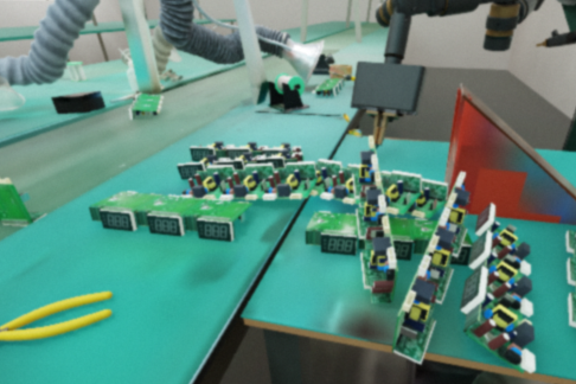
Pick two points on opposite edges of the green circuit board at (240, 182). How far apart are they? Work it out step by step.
Physical size ≈ 21.0 cm
Edge pixels: (189, 184), (317, 179)
Apparent size = √((317 − 189)² + (184 − 179)²) = 128 px
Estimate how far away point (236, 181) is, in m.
0.558
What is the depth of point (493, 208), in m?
0.447
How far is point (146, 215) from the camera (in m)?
0.463
